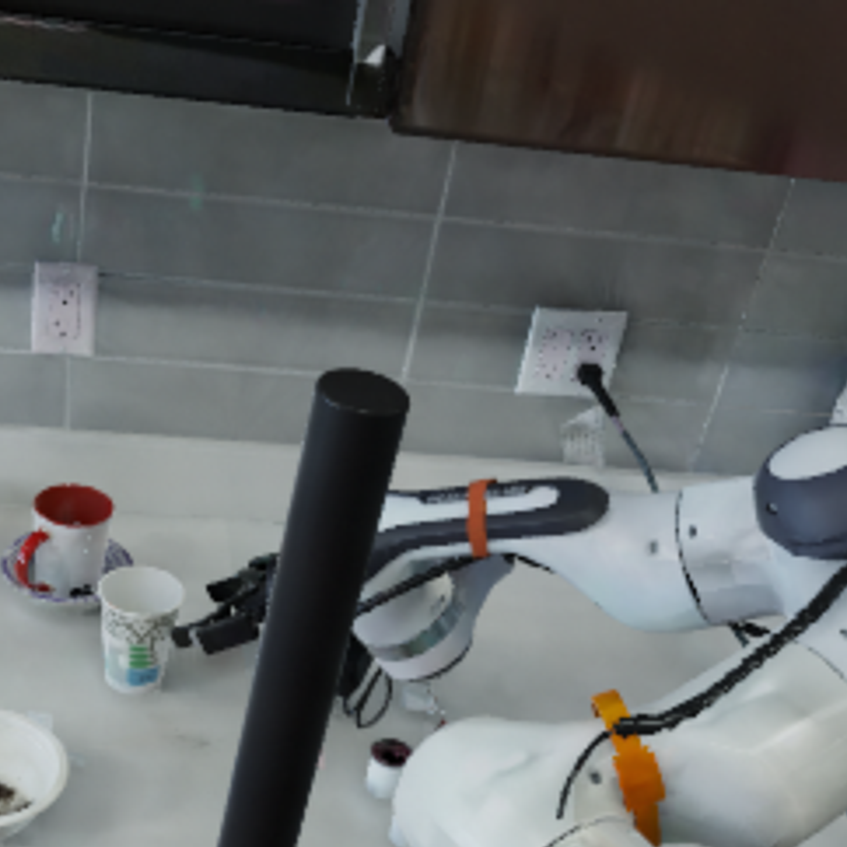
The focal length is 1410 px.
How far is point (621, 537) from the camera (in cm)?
106.1
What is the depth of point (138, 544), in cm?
171.5
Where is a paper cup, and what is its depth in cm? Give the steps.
Location: (127, 589)
Edge pixels: (141, 567), (141, 692)
Span in the image = 692 − 567 = 125 px
Actual span ≈ 13.1 cm
Distance from the camera = focal length × actual span / span in the image = 1410 × 13.1 / 125 = 147.8 cm
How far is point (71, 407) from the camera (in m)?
1.695
